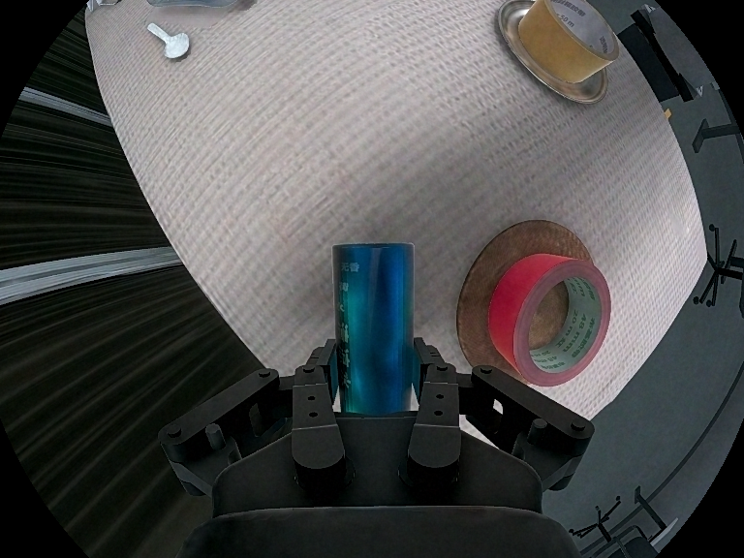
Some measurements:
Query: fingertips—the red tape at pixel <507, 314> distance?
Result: I estimate 10.1 cm.
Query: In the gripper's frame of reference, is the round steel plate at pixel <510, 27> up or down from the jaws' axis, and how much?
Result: Go 28.9 cm up.
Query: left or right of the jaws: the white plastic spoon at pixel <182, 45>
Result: Pretty sure it's left.
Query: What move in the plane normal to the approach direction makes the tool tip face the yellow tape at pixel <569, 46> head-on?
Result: Correction is 16.6 cm to the right and 24.2 cm up.
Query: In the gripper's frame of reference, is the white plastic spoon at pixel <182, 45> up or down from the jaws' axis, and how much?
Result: Looks like 29.4 cm up.
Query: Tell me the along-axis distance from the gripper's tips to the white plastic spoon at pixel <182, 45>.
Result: About 6.2 cm along the axis.
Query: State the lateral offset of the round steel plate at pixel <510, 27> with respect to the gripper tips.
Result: 13.5 cm to the right to line up with the round steel plate at pixel <510, 27>.
